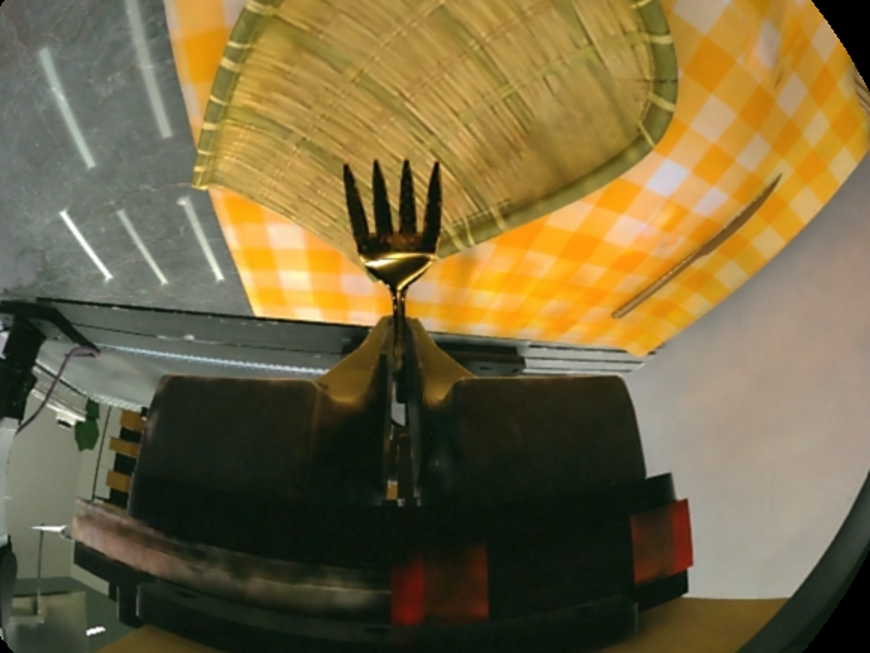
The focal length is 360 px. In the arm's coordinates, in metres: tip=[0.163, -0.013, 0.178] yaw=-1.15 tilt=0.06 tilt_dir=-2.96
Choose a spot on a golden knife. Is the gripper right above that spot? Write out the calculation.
Golden knife: at (713, 243)
Spot straight below the gripper: (403, 182)
Offset right in the picture: about 0.253 m
Offset up in the picture: about -0.029 m
Picture right, in the arm's axes = (cos(yaw), sin(yaw)) = (cos(-1.15), sin(-1.15)) = (0.408, -0.913)
Picture up, in the arm's axes = (-sin(yaw), cos(yaw)) = (0.913, 0.408)
Move = offset right * picture right + offset up * picture up = 0.253 * (0.408, -0.913) + (-0.029) * (0.913, 0.408) = (0.077, -0.243) m
Goal = tip + move = (0.163, -0.013) + (0.077, -0.243) = (0.240, -0.256) m
Length of the move = sqrt(0.077^2 + (-0.243)^2) = 0.255 m
Lined up (within 0.02 m)? 0.255 >= 0.02, so no
